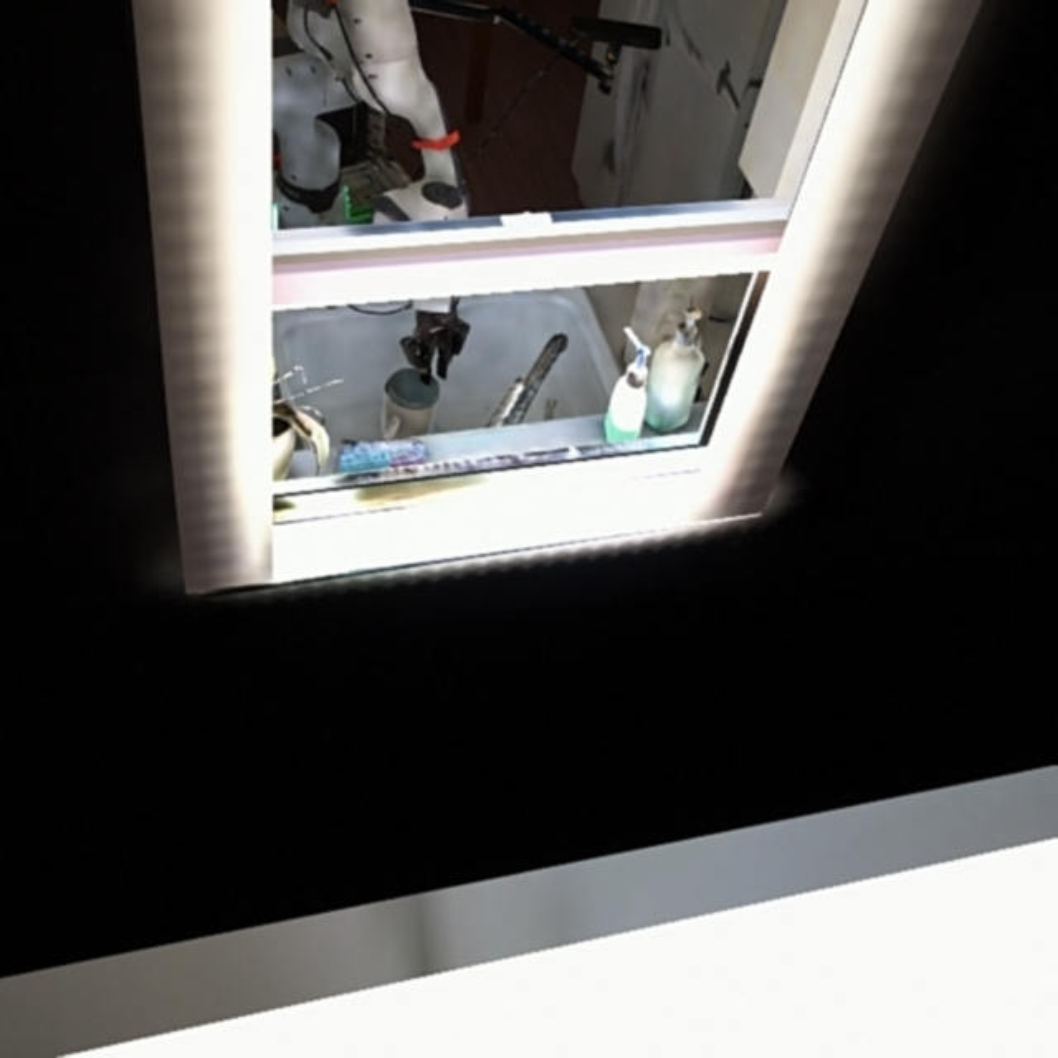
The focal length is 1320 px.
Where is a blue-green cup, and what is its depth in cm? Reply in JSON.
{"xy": [414, 390], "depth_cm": 238.9}
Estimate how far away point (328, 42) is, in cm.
225.1
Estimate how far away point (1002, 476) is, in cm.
201.5
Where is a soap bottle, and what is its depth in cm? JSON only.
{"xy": [633, 395], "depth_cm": 182.5}
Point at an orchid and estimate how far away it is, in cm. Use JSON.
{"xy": [308, 432], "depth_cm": 170.1}
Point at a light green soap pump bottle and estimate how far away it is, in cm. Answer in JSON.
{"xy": [676, 379], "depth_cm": 184.5}
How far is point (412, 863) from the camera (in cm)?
254.3
